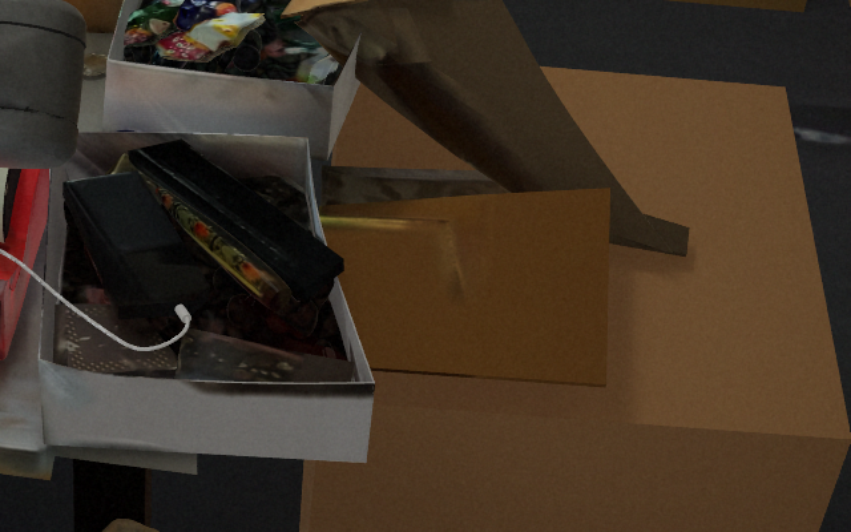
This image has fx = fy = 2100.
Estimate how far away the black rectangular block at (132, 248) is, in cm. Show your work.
True size ≈ 7.7 cm
Opposite edges: (94, 266), (175, 229)
Apparent size = √((175 − 94)² + (266 − 229)²) = 89 px
Distance = focal length × true size / apparent size = 2100 × 7.7 / 89 = 181.7 cm
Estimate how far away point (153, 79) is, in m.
1.957
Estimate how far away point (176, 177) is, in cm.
181.6
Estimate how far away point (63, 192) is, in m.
1.801
